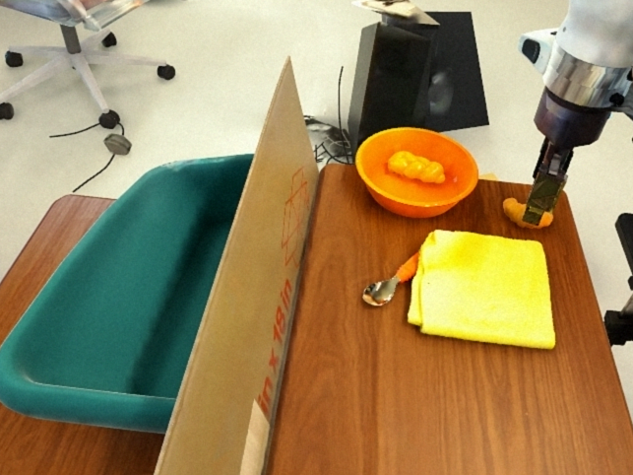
Depth estimate for the orange bowl at (436, 195), please. Answer in inches.
=> Around 30.2 inches
Depth estimate for the spoon at (381, 291), please. Answer in inches.
=> Around 25.7 inches
Depth estimate for the lumpy braided toy at (396, 163), please. Answer in inches.
=> Around 30.7 inches
Depth estimate for the yellow towel at (449, 271), please. Answer in inches.
=> Around 25.7 inches
Depth estimate for point (381, 378), please. Answer in inches.
=> Around 22.8 inches
